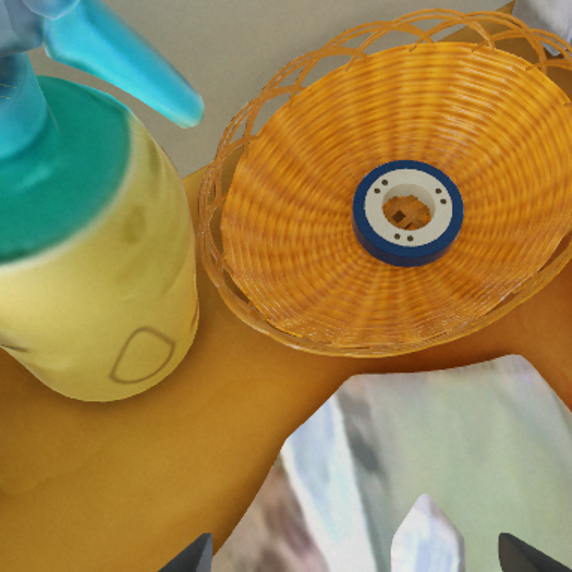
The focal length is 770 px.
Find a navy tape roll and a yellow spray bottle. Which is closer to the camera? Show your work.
Navy tape roll: at (406, 178), depth ~ 36.7 cm
Yellow spray bottle: at (62, 285), depth ~ 23.7 cm
Comparison: 23.7 < 36.7
Closer to the camera: yellow spray bottle
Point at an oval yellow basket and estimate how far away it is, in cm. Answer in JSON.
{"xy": [479, 114], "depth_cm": 38.4}
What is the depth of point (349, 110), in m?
0.378
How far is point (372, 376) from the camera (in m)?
0.334
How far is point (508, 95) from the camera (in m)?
0.375
